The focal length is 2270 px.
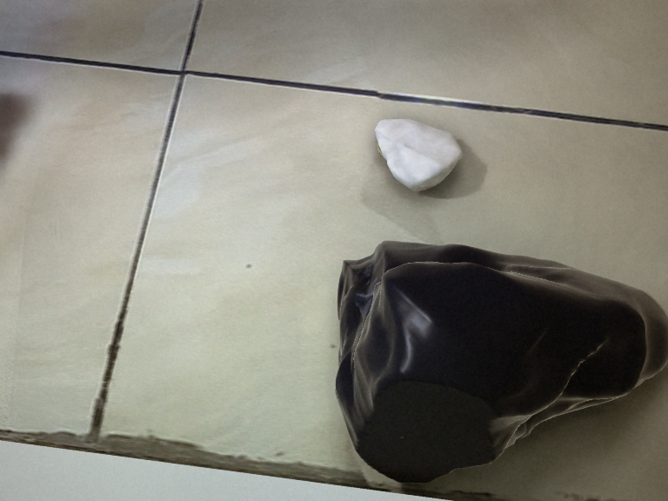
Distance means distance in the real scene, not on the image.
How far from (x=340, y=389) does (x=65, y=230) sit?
280 mm

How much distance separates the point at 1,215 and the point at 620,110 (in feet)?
1.52

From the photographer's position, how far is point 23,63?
1.73 meters

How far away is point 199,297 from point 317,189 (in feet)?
0.40

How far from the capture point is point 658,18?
5.674ft

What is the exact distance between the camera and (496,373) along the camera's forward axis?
1.40 metres

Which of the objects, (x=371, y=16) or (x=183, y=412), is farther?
(x=371, y=16)

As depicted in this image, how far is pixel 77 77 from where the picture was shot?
1.72 metres

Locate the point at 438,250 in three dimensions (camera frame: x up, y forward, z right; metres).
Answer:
(0.000, 1.547, 0.071)

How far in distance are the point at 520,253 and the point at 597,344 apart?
0.18m

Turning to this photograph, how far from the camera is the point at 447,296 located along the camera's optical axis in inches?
55.55

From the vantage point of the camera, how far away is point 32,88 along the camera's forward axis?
1720mm

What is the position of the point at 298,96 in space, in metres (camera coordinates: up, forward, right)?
(0.116, 1.705, -0.026)

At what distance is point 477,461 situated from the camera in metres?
1.47

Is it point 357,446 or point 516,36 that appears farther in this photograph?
point 516,36

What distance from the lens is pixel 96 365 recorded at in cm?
158.8

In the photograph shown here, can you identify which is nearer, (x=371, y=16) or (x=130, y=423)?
(x=130, y=423)

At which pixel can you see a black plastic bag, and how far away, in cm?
[447,383], 138.8 cm
